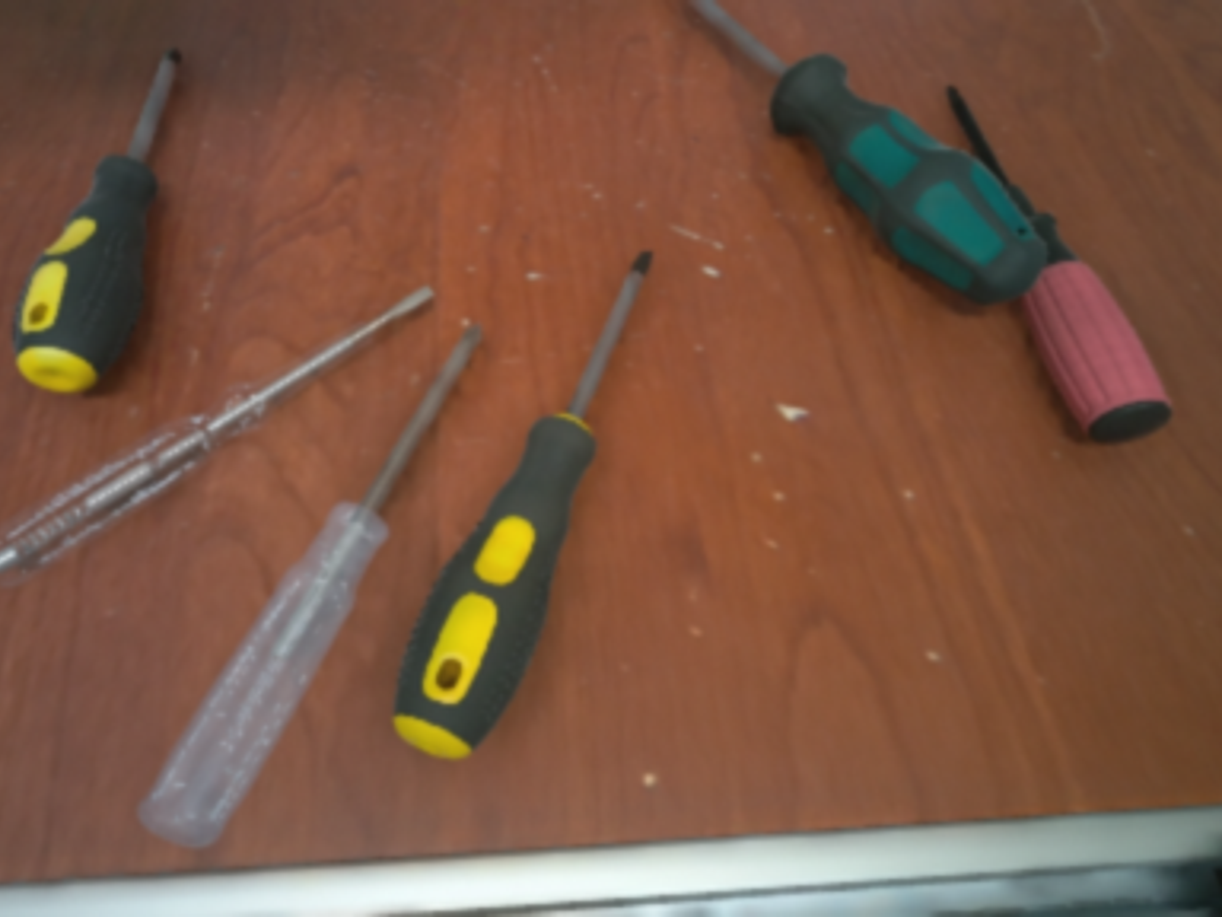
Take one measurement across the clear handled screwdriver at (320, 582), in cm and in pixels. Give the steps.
Real size ≈ 1.6 cm
Endpoints: (293, 565), (352, 602)
Apparent size = √((352 - 293)² + (602 - 565)²) = 70 px
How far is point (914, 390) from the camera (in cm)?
21.0
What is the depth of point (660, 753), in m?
0.160
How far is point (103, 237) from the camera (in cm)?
19.8
